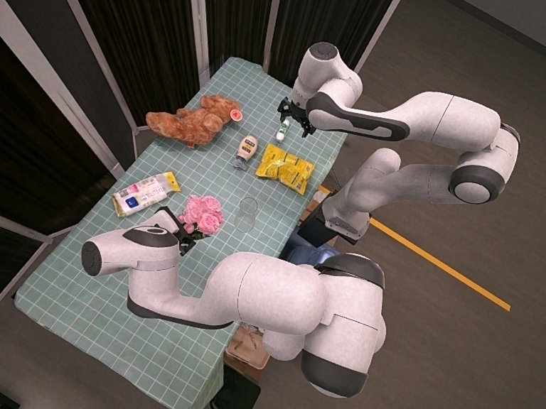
The actual length of the yellow snack bag at (280, 162) is close to 0.2 m.
Between the pink flowers at (200, 211) and the brown plush toy at (199, 130), the nearer to the camera turns out to be the pink flowers.
